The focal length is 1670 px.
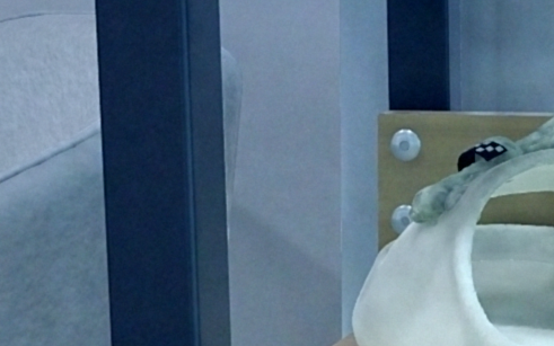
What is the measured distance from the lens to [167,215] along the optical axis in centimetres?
42.3

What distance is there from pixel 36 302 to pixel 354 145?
0.795ft

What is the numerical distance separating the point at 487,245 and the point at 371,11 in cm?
13.9

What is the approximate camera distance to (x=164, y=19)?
41.6 cm

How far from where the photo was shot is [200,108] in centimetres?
42.5

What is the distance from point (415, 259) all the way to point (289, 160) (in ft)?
3.115

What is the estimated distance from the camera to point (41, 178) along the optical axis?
0.905m

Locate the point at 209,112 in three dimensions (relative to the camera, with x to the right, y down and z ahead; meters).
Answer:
(-0.017, -0.016, 0.431)

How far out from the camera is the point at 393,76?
68.6cm

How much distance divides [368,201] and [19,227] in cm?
22.9

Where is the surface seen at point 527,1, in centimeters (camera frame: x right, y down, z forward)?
(10.6, -7.3, 70.8)

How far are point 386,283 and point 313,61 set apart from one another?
3.011 feet

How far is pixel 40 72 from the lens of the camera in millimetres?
1371

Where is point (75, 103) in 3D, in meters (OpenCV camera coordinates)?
(-0.158, -0.055, 1.322)

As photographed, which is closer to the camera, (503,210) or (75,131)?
(503,210)

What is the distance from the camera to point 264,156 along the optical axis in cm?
149.8

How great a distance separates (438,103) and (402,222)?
0.052m

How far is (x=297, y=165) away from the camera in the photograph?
148.9 centimetres

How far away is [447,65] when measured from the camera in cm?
67.9
